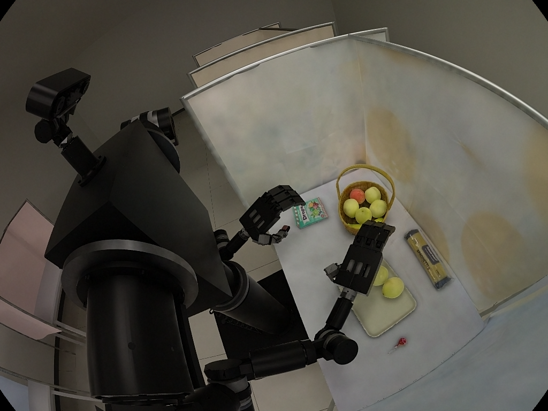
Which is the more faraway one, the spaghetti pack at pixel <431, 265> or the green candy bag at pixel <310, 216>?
The green candy bag, I'd say.
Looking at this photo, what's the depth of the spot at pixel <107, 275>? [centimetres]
Its depth is about 21.9 centimetres.
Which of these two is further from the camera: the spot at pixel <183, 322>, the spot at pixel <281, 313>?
The spot at pixel <281, 313> is the farther one.
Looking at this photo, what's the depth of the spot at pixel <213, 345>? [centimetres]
About 147.8 centimetres from the camera.
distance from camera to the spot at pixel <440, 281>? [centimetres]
Roughly 65.5 centimetres from the viewpoint.
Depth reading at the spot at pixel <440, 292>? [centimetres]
65.2 centimetres from the camera.
